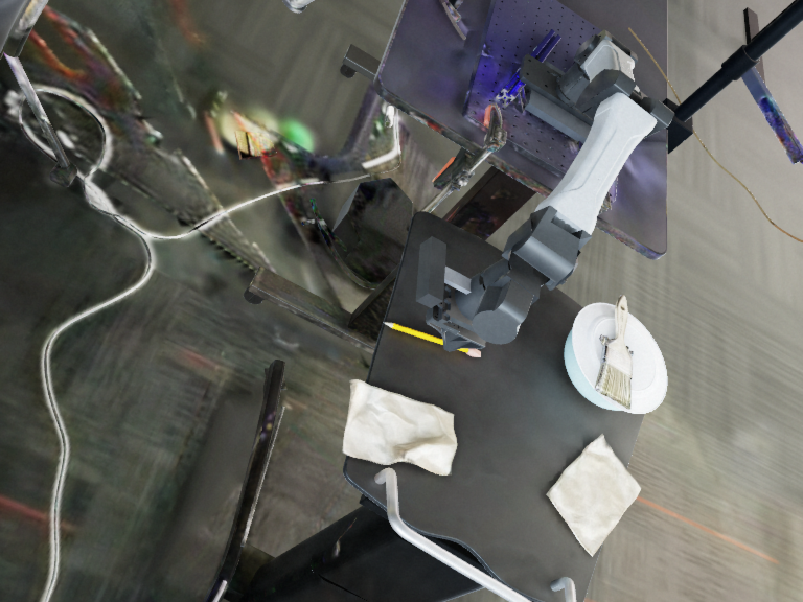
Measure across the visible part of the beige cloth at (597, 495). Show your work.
True size ≈ 11.0 cm
Edges: (567, 467), (620, 517)
Size in pixels = √((620 − 567)² + (517 − 467)²) = 73 px
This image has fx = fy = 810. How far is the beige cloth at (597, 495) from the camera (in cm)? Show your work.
Distance = focal length × true size ÷ size in pixels = 810 × 11.0 ÷ 73 = 122.1 cm
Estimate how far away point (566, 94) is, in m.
1.386
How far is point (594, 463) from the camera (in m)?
1.236
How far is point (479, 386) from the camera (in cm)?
120.3
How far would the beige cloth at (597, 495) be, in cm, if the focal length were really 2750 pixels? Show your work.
Distance = focal length × true size ÷ size in pixels = 2750 × 11.0 ÷ 73 = 414.4 cm
